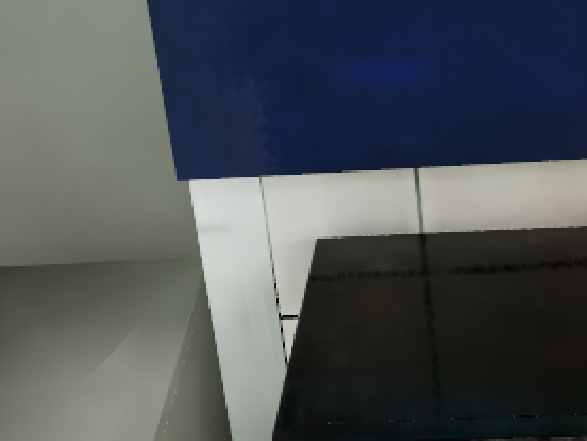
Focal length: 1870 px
### Guess how far pixel [571, 58] is from the lens.
[A] 110 cm
[B] 155 cm
[B]

### Which is more close to camera, pixel [430, 188] or pixel [190, 15]?
[A] pixel [430, 188]
[B] pixel [190, 15]
[B]

### Please tell me the depth of pixel [492, 405] as seen from the camera.
[A] 335 cm
[B] 171 cm
[B]

### How far is pixel [409, 271] from me, looking through this camera?
[A] 122 cm
[B] 195 cm
[C] 310 cm
[D] 77 cm
[B]

### Which one is deeper in the image, pixel [513, 84] or pixel [190, 295]?
[A] pixel [190, 295]
[B] pixel [513, 84]
[A]

